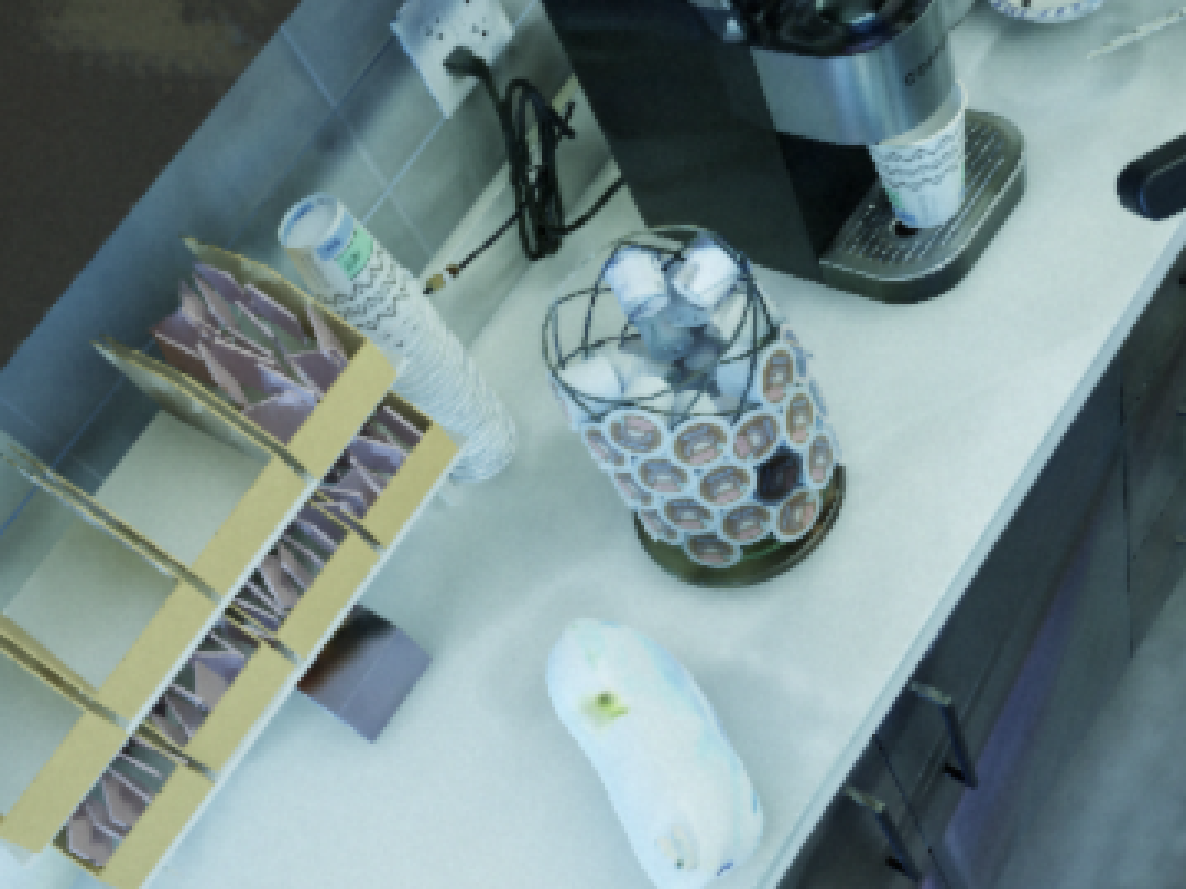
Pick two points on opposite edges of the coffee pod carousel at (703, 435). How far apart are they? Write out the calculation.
Physical span ≈ 31.6 cm
Edges: (608, 245), (774, 577)
Apparent span = √((774 - 608)² + (577 - 245)²) = 371 px
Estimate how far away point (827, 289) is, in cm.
121.6
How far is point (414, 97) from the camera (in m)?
1.228
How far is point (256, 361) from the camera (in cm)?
99.4
